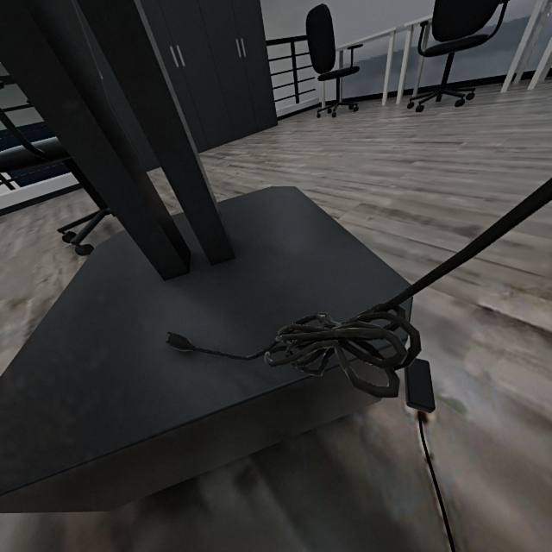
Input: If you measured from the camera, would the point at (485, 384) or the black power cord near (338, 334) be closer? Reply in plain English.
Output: Depth-wise, of the point at (485, 384) and the black power cord near (338, 334), the nearer is the black power cord near (338, 334).
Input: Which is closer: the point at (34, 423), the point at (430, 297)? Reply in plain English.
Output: Depth-wise, of the point at (34, 423) and the point at (430, 297), the nearer is the point at (34, 423).
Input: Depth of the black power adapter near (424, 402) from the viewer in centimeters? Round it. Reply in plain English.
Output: The estimated depth of the black power adapter near (424, 402) from the camera is 37 centimetres.
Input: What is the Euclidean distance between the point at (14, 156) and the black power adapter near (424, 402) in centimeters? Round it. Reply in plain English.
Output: The Euclidean distance from the point at (14, 156) to the black power adapter near (424, 402) measures 161 centimetres.
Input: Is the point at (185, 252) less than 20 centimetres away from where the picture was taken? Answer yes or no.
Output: No
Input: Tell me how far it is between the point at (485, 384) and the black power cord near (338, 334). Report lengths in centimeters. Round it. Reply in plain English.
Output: A string stretched from the point at (485, 384) to the black power cord near (338, 334) would measure 49 centimetres.
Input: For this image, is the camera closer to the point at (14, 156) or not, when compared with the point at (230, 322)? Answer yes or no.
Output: No
